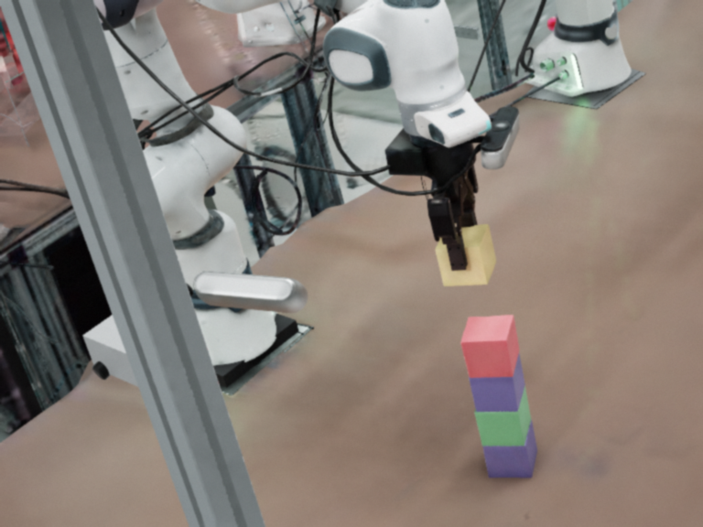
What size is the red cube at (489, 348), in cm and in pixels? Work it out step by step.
Real size ≈ 8.0 cm
Edge pixels: (488, 316), (491, 376)
Apparent size = √((491 − 488)² + (376 − 316)²) = 60 px
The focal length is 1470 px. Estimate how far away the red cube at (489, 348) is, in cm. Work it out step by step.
Distance from the camera = focal length × real size / apparent size = 1470 × 8.0 / 60 = 196.0 cm
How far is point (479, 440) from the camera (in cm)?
210.0
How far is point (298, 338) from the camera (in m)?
2.43
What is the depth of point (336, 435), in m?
2.18
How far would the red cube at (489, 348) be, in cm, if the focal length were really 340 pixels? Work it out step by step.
Distance from the camera = focal length × real size / apparent size = 340 × 8.0 / 60 = 45.3 cm
